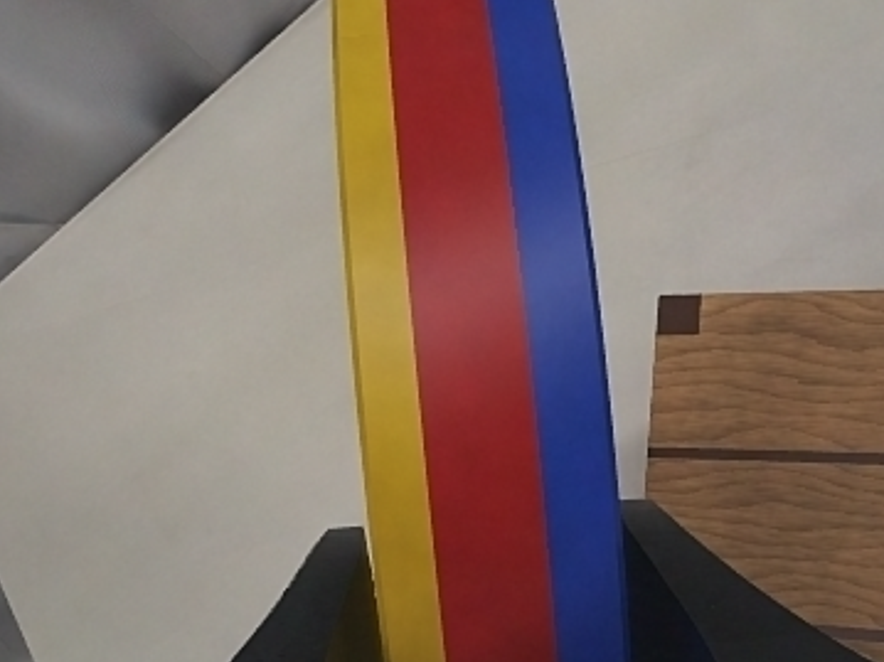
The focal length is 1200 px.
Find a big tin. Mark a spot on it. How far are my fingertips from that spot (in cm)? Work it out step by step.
Where the fingertips would meet: at (497, 596), depth: about 12.3 cm
Big tin: at (498, 483), depth: about 9.5 cm
Ahead = object depth - fingertip depth = 9.5 - 12.3 = -2.8 cm
Right of the fingertips: about -0.2 cm
Down from the fingertips: about -1.3 cm
Distance = sqrt(ahead^2 + right^2 + down^2) = sqrt((-2.8)^2 + (-0.2)^2 + (-1.3)^2) = 3.1 cm
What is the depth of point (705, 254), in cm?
43.4
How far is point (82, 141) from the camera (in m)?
0.53
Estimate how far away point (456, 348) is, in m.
0.10
